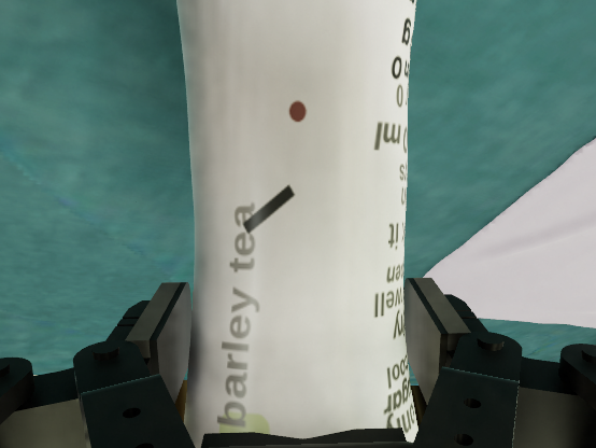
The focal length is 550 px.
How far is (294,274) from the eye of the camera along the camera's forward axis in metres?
0.12

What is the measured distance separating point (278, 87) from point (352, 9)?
2.2 cm

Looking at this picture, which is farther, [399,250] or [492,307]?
[492,307]

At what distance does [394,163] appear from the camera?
12.0 centimetres

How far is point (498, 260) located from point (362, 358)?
12.30 inches

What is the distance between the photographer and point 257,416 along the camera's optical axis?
11.7 cm

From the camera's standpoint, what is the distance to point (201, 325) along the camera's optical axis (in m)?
0.12

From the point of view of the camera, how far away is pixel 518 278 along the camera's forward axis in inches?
17.31

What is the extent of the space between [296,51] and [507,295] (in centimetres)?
41.2

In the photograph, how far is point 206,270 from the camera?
0.406ft

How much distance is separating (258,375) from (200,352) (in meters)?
0.02

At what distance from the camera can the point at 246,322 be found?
0.12 m

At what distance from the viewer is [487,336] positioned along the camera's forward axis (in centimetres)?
10.8

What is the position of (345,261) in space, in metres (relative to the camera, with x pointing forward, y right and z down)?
(0.116, 0.010, 0.008)

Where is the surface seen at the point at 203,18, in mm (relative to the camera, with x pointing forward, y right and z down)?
(116, -20, -43)

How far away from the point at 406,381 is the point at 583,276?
0.39 metres

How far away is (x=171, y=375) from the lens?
12.7cm

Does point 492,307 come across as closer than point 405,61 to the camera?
No

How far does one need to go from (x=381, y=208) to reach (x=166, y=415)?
0.06 m

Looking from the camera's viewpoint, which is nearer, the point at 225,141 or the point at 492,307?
the point at 225,141

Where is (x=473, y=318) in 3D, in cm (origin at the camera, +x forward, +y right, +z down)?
(13.2, 4.3, 2.3)
